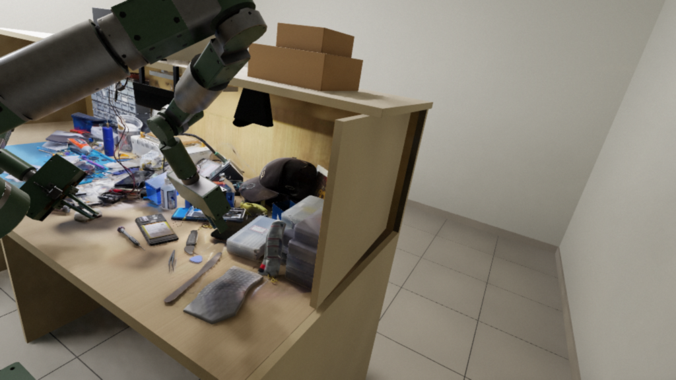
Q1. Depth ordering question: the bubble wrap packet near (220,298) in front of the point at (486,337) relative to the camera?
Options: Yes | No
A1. Yes

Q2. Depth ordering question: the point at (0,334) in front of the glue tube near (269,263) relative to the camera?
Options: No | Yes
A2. No

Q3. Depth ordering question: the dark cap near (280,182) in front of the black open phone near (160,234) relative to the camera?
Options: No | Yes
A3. No

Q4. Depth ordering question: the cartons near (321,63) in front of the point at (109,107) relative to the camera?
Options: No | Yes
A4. Yes

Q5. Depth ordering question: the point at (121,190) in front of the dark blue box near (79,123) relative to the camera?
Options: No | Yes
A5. Yes

